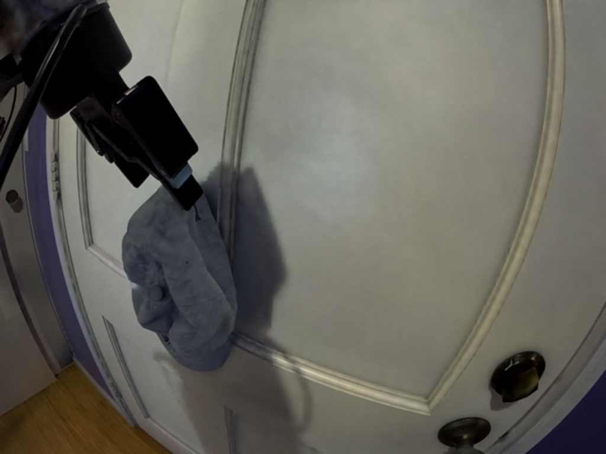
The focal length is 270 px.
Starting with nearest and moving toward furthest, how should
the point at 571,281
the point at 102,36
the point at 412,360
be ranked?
the point at 102,36, the point at 571,281, the point at 412,360

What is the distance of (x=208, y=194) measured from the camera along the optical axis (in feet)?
0.861

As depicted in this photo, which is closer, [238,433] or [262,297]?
[262,297]

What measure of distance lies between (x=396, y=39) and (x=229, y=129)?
0.169 m

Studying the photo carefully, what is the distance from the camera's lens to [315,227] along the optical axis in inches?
9.70

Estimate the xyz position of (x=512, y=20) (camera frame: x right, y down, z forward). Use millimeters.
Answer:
(172, -170, 127)

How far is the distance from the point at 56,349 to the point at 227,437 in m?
1.166

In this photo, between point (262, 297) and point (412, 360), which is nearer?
point (412, 360)

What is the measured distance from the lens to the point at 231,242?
0.929 ft

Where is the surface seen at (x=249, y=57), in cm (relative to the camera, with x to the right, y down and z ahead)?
(-5.0, -16.0, 21.7)

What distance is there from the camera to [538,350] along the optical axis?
0.171 m

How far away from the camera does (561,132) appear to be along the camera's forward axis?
12.8cm

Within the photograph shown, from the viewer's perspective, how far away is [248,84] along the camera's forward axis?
0.229 metres

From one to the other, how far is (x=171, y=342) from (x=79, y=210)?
0.386 metres

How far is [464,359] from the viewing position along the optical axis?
210 millimetres

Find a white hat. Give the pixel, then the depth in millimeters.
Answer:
(177, 261), 191 millimeters

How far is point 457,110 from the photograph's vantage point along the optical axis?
0.173 metres

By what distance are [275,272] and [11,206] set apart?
1.148m
